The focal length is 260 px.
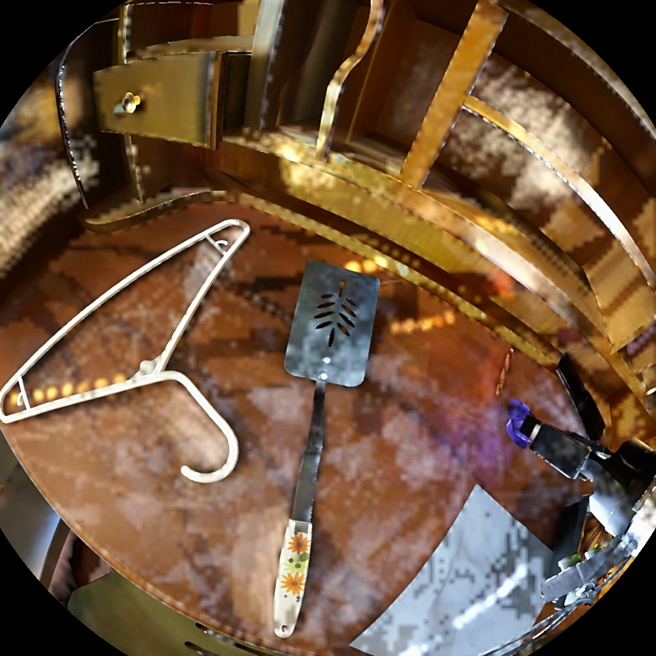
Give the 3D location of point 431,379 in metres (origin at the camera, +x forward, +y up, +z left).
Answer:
(0.281, -0.059, -0.117)

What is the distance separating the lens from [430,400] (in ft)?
0.88

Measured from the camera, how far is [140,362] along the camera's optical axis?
213mm

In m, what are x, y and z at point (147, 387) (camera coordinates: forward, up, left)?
(0.203, -0.055, 0.169)

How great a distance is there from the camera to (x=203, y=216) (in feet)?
1.10

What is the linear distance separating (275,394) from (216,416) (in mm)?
57

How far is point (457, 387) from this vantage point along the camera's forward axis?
0.931 feet

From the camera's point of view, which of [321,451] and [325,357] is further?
[325,357]

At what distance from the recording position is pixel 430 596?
5.73 inches

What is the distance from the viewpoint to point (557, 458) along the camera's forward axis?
0.454ft

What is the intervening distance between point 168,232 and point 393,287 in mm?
318

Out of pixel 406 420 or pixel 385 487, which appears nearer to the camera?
pixel 385 487

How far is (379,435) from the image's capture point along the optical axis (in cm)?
23.5

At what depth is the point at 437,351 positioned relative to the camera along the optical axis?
0.30 m

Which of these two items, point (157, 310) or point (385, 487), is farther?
point (157, 310)

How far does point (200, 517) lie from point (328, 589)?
125 millimetres

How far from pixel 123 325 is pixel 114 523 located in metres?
0.20
